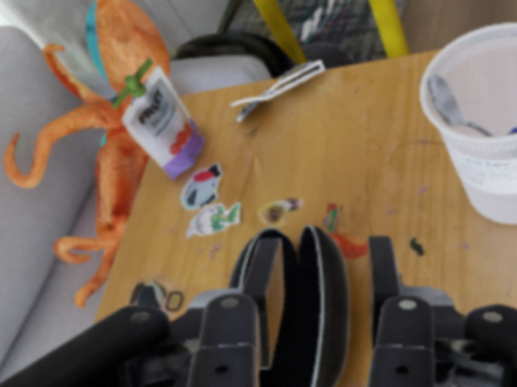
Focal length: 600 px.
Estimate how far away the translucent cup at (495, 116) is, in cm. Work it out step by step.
Actual span ≈ 16.1 cm
Edge pixels: (479, 213), (511, 22)
Span in pixels = √((511 − 479)² + (213 − 22)²) = 194 px
Depth = focal length × actual span ÷ span in pixels = 600 × 16.1 ÷ 194 = 49.8 cm
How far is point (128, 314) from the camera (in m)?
0.131
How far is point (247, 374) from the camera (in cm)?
10.6
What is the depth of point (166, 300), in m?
0.603
